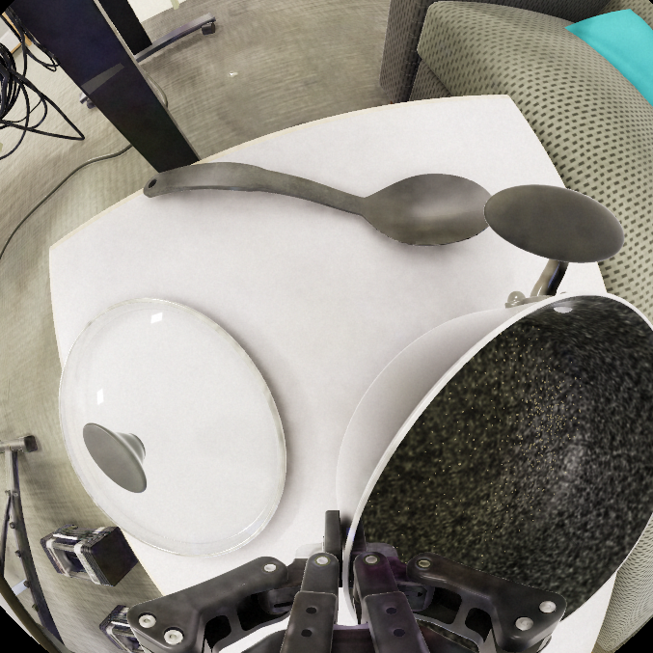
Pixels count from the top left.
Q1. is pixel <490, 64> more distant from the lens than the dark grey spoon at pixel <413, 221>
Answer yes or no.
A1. Yes.

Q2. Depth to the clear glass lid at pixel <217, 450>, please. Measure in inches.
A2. The camera is 7.6 inches from the clear glass lid at pixel <217, 450>.

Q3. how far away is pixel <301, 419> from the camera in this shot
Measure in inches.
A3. It's about 8.8 inches away.

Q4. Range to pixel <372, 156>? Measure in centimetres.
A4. 23.3 centimetres from the camera.

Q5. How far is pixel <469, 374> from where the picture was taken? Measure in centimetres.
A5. Depth: 20.6 centimetres.

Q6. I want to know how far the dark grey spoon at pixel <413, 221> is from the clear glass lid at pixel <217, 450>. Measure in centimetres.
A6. It comes to 22.4 centimetres.

